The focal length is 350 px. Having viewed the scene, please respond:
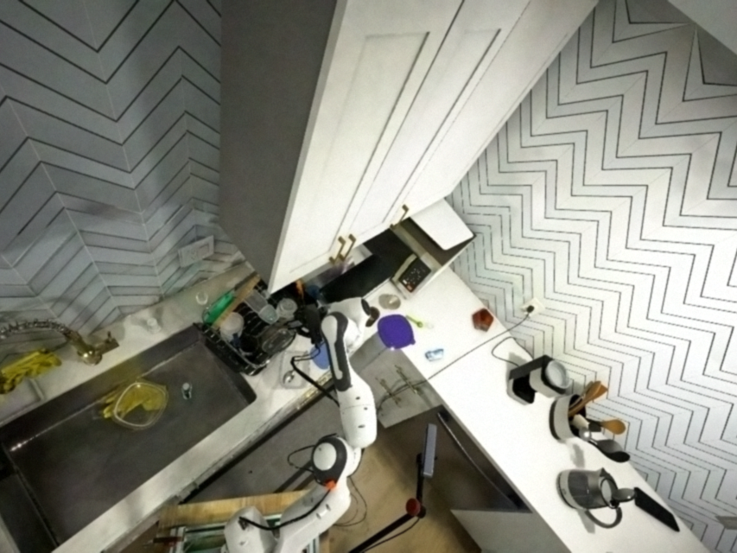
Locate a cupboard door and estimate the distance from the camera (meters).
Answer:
[378,92], 0.713 meters

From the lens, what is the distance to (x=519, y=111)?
1435mm

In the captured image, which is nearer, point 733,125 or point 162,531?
point 733,125

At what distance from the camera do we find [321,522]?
0.95 meters

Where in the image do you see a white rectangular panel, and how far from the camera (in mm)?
[436, 225], 1707 mm

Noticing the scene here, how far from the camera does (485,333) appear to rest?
1.93m

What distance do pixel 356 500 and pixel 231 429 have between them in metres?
1.25

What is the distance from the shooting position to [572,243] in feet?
4.99

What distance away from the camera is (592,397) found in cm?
168.9

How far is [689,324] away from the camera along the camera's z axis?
1342mm

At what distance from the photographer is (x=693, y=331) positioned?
1344mm

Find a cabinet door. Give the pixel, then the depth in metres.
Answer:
(454, 60), 0.817 metres

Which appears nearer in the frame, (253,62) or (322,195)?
(253,62)

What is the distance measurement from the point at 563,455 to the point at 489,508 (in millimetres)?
500

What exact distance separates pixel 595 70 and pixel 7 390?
213.5 cm

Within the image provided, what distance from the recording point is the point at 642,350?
151.4 centimetres

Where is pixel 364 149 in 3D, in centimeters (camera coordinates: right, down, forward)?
(-1.0, -31.4, 86.0)

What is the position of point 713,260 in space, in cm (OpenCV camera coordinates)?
(122.8, -5.7, 120.5)

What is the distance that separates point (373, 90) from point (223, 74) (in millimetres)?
376

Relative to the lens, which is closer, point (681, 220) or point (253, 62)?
point (253, 62)
